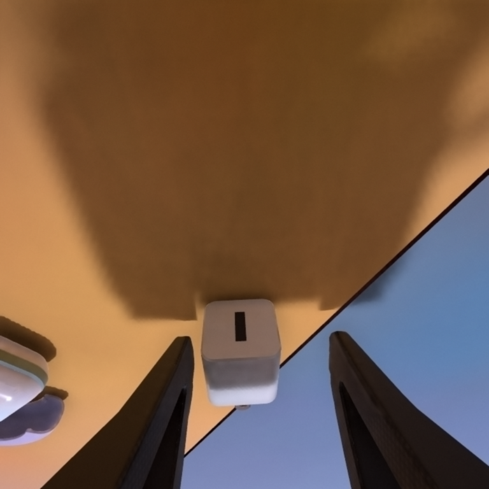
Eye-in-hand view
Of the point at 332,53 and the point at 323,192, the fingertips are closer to the point at 323,192.
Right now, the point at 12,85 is 100 mm from the gripper tips.
